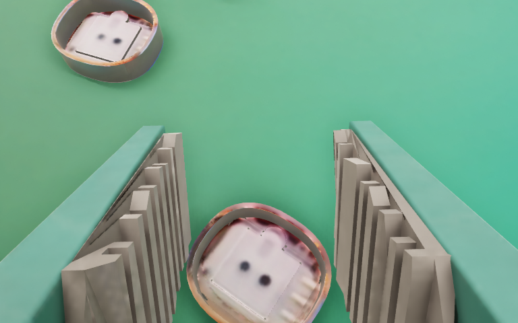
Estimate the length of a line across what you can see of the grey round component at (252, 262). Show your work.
Physical span ≈ 2.9 cm
Endpoints: (186, 262), (329, 262)
Span in the image = 329 - 186 = 143 px
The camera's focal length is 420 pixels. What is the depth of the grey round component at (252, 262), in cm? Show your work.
Distance from the camera = focal length · physical span / span in the image = 420 · 2.9 / 143 = 8.5 cm
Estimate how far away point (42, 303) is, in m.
0.033
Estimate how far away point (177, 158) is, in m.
0.072
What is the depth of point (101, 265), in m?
0.037
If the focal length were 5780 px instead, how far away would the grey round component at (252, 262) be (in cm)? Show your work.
Distance from the camera = focal length · physical span / span in the image = 5780 · 2.9 / 143 = 117.2 cm
